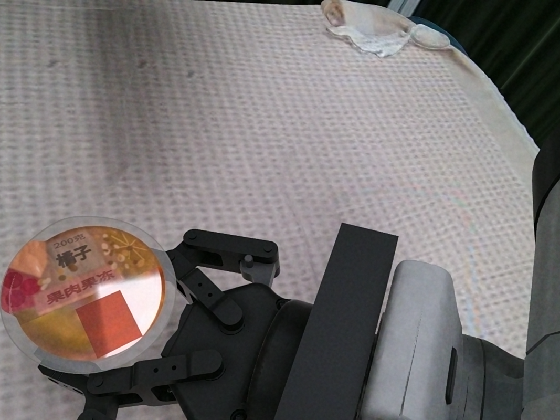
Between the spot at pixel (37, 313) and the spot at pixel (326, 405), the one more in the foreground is the spot at pixel (326, 405).
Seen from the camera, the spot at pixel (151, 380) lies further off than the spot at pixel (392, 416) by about 3.1 inches.
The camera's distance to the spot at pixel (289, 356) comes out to 8.6 inches.
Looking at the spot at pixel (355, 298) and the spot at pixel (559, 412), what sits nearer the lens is the spot at pixel (559, 412).
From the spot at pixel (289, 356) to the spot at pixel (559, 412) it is 4.4 inches.
